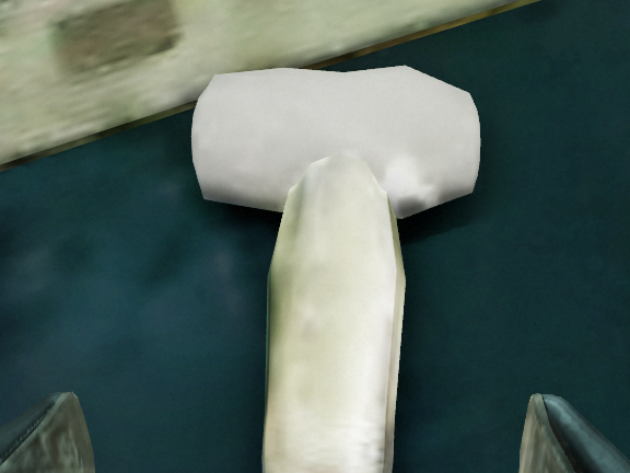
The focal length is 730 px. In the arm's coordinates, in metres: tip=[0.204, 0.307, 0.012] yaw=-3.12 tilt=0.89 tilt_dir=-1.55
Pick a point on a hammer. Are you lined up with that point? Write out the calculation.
Hammer: at (346, 350)
Going straight down, the gripper lands at: (315, 455)
Error right in the image ≈ 0.005 m
Error up in the image ≈ 0.019 m
Image right, in the arm's axes = (cos(yaw), sin(yaw)) = (cos(-3.12), sin(-3.12)) = (-1.000, -0.022)
Image up, in the arm's axes = (-sin(yaw), cos(yaw)) = (0.022, -1.000)
Move = error right * image right + error up * image up = 0.005 * (-1.000, -0.022) + 0.019 * (0.022, -1.000) = (-0.005, -0.019) m
Target = tip + move = (0.204, 0.307) + (-0.005, -0.019) = (0.199, 0.288) m
Distance to move = sqrt((-0.005)^2 + (-0.019)^2) = 0.01965 m
Lined up (within 0.02 m)? 0.01965 < 0.02, so yes
